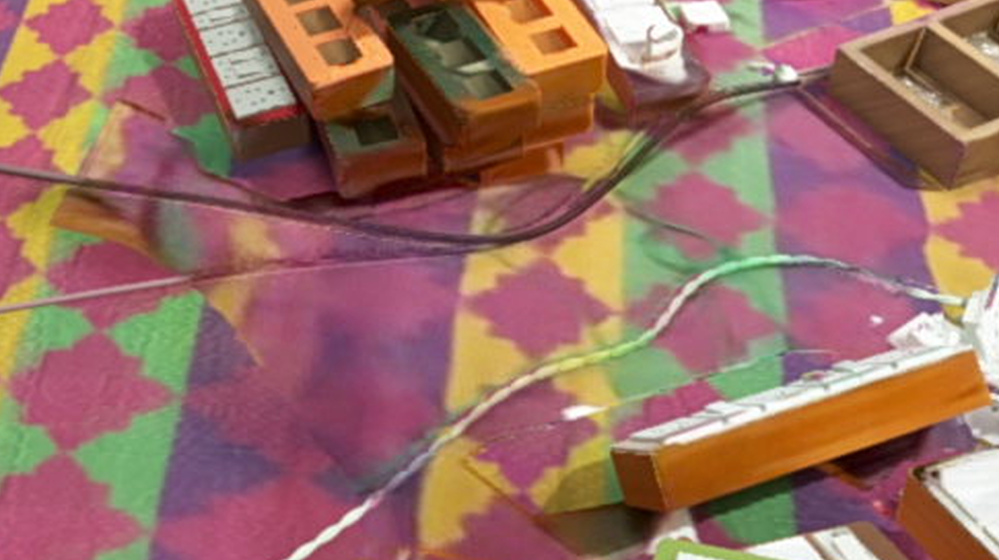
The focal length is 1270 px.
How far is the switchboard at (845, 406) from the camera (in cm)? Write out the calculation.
Actual size: about 25.4 cm
Opposite edges: (618, 482), (979, 362)
Size in pixels = sqrt((979 - 618)^2 + (482 - 362)^2) = 380 px
Depth = focal length * actual size / size in pixels = 1270 * 25.4 / 380 = 84.9 cm
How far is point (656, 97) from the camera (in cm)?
115.0
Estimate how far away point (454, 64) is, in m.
1.11
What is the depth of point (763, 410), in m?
0.83
